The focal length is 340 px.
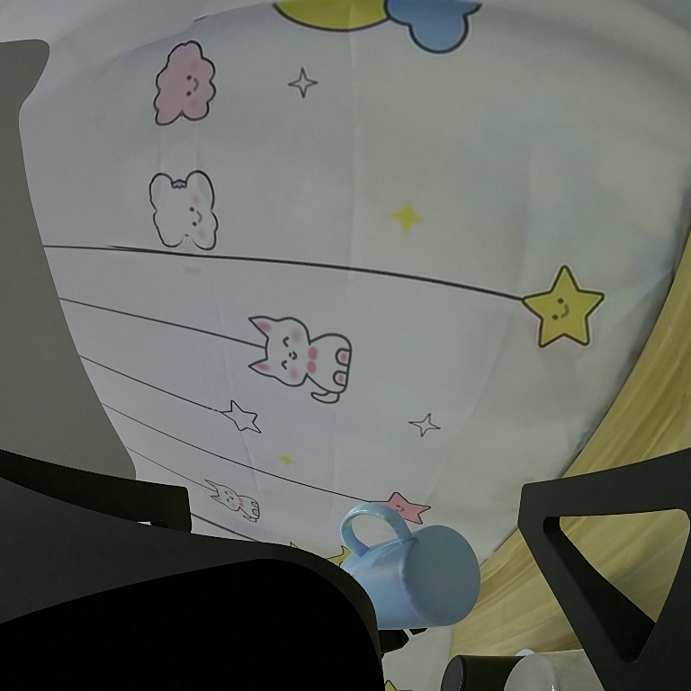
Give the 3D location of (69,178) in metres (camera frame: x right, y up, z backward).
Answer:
(-0.399, 0.241, -0.342)

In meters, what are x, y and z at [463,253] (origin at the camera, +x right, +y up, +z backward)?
(0.113, 0.088, -0.307)

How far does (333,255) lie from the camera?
342mm

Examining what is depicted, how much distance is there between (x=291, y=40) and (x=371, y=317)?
0.29 metres

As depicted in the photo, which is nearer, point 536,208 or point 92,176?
point 536,208

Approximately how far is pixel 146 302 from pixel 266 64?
364 millimetres

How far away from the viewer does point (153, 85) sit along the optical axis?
0.853ft

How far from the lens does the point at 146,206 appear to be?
346mm

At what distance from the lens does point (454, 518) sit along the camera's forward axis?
0.50m

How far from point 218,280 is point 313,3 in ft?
1.06

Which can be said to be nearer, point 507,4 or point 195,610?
point 195,610

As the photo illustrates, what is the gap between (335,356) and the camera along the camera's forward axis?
398 mm

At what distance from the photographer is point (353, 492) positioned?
1.770 feet

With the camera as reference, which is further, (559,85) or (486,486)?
(486,486)

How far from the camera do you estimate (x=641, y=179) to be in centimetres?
19.5

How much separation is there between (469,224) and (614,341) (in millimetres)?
199

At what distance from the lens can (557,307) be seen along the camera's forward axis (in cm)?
30.0
